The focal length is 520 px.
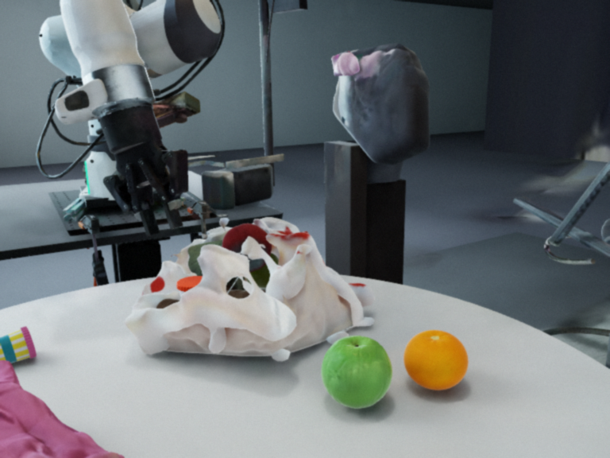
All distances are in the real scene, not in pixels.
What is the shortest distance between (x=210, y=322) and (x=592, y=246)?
1127mm

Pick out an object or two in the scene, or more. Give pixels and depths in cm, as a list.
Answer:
- orange fruit (447, 354): 57.5 cm
- green toy fruit (360, 381): 53.6 cm
- grey faceted slab (368, 79): 176.6 cm
- dark grey equipment (252, 177): 128.2 cm

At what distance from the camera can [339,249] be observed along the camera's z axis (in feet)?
6.80

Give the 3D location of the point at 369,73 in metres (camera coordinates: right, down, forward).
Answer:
(0.219, -0.525, 1.760)

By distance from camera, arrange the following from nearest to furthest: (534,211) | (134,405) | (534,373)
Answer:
(134,405), (534,373), (534,211)

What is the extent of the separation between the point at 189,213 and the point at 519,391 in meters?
0.78

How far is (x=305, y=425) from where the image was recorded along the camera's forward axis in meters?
0.54

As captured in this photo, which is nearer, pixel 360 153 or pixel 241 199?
pixel 241 199

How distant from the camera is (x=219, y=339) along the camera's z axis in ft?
2.06

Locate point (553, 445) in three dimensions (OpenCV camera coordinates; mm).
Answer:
(240, 209, 503)

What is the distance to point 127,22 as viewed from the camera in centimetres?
71.2

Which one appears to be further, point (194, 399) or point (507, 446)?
point (194, 399)

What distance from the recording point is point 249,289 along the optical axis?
64.3 centimetres

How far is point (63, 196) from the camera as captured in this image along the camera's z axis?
52.98 inches

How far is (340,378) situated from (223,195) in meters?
0.74

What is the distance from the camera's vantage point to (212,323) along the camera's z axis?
623 millimetres

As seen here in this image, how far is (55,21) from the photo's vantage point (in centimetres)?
104.8

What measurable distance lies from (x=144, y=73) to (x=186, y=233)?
0.43 metres
